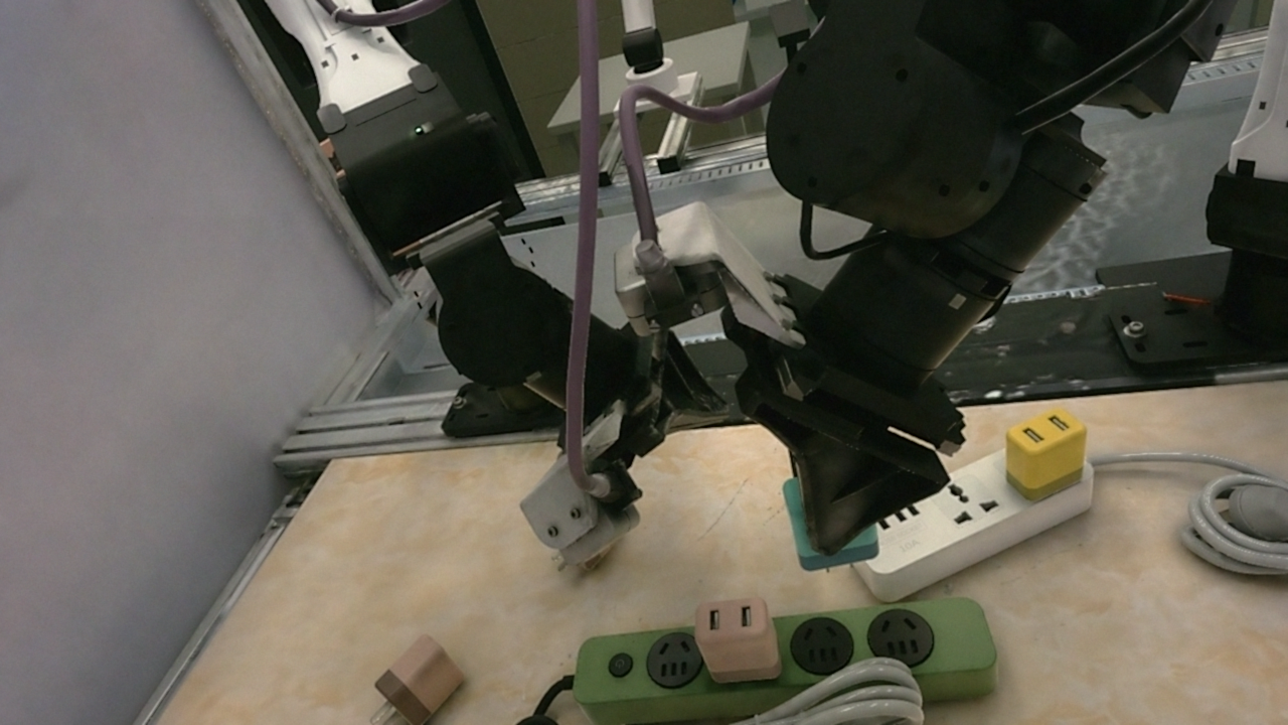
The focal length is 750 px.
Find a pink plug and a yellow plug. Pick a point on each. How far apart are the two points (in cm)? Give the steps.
Pink plug: at (746, 648), depth ≈ 41.6 cm
Yellow plug: at (1029, 465), depth ≈ 45.6 cm
Difference across the image ≈ 20.1 cm
Depth difference = 45.6 − 41.6 = 4.0 cm
Distance = √(difference across the image² + depth difference²) = √(20.1² + 4.0²) = 20.5 cm
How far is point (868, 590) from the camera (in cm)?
49.7
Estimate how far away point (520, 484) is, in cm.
67.6
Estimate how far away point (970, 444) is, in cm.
56.4
